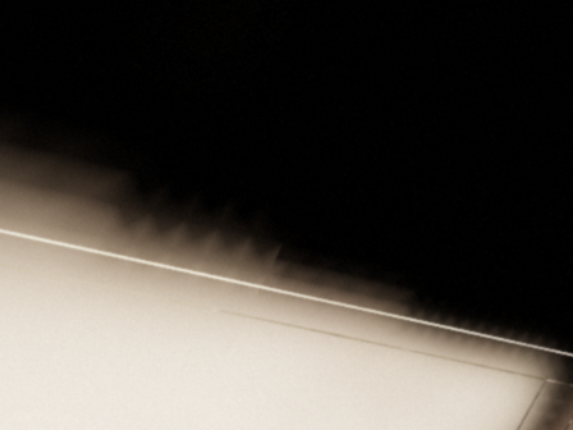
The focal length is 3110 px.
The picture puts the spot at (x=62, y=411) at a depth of 12.6 feet.
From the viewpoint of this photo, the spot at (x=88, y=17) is 11.6 feet away.
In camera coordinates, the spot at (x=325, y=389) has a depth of 13.1 feet.
